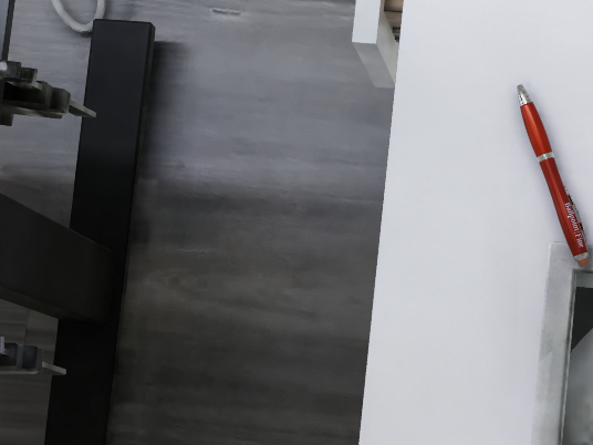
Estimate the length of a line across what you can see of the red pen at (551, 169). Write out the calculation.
Actual size ≈ 13.5 cm
Edges: (520, 84), (586, 265)
Apparent size = √((586 - 520)² + (265 - 84)²) = 193 px
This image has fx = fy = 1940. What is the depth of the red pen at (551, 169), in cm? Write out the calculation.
Depth = focal length · actual size / apparent size = 1940 · 13.5 / 193 = 135.7 cm
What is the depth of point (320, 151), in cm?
226.2
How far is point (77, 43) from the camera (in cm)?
231.2
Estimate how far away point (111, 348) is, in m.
2.182
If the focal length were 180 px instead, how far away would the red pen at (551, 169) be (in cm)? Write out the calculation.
Depth = focal length · actual size / apparent size = 180 · 13.5 / 193 = 12.6 cm
